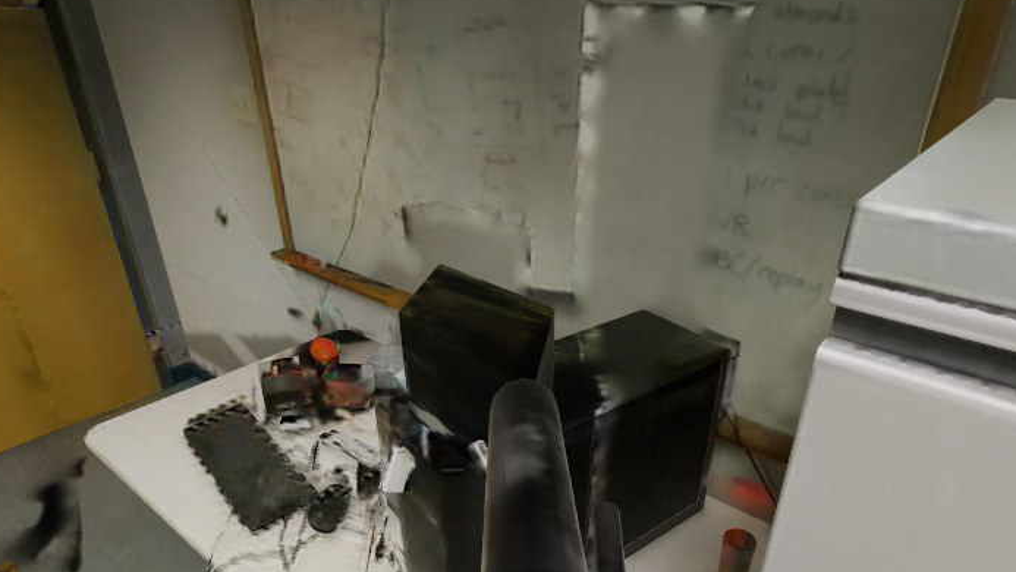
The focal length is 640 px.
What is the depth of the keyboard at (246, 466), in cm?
142.6
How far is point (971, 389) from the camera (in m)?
0.252
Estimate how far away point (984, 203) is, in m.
0.250
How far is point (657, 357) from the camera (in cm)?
113.4
